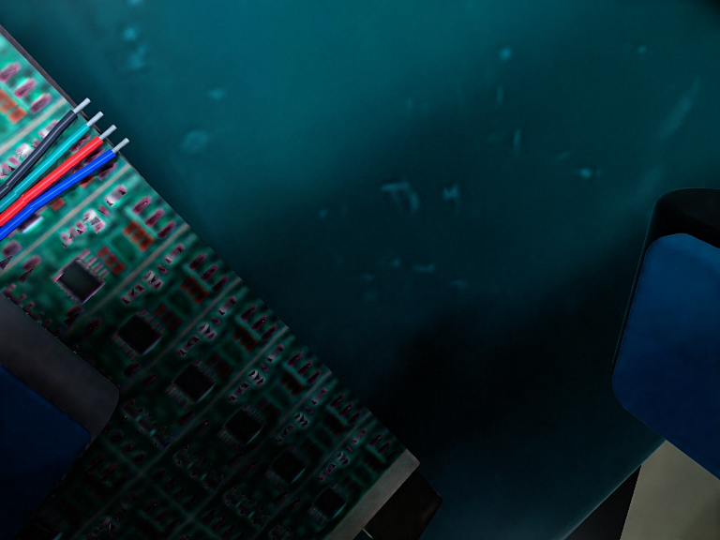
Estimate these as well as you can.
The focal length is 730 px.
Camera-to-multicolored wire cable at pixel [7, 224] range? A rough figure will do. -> 10 cm
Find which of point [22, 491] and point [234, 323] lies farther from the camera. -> point [234, 323]
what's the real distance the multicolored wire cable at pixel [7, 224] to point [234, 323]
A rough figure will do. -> 4 cm
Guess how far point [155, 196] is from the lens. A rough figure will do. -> 11 cm
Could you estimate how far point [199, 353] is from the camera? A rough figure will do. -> 11 cm
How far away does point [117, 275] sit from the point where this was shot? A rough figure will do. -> 11 cm
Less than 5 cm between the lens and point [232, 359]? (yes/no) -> no
